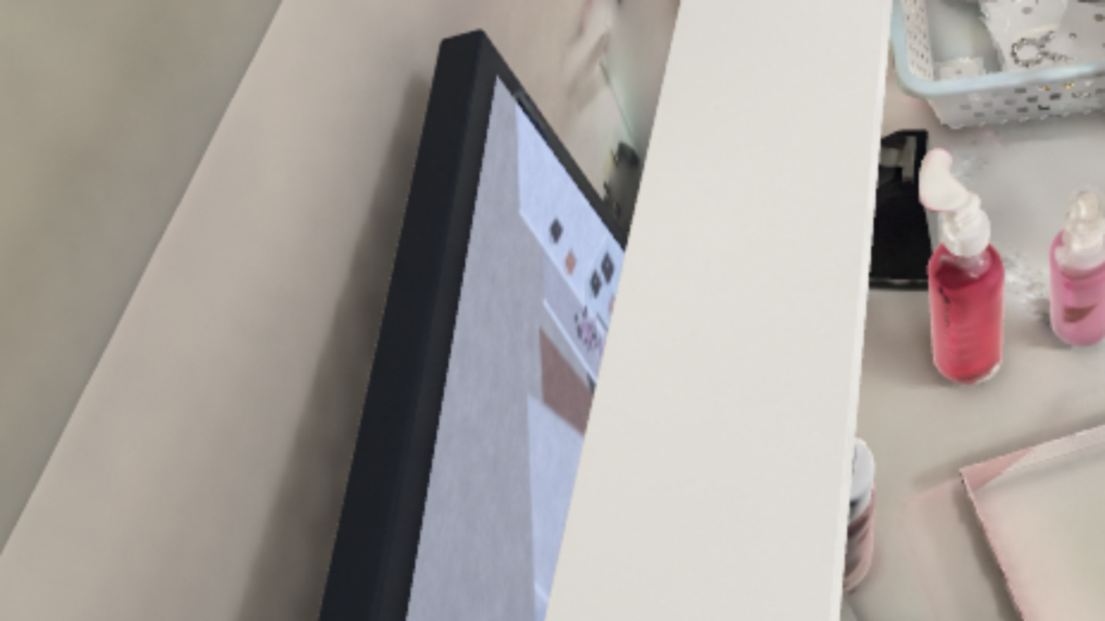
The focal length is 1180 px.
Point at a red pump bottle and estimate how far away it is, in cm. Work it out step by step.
Position in the image: (955, 337)
Endpoints: (931, 312), (1004, 312)
Size in the image = 1004 − 931 = 73 px
True size ≈ 3.8 cm
Depth = focal length × true size ÷ size in the image = 1180 × 3.8 ÷ 73 = 61.4 cm
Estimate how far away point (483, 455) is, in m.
0.434
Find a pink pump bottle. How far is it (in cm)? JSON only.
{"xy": [1094, 318], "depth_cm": 67.0}
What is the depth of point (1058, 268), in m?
0.643
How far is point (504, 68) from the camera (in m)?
0.525
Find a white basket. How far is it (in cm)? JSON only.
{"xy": [948, 29], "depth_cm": 86.5}
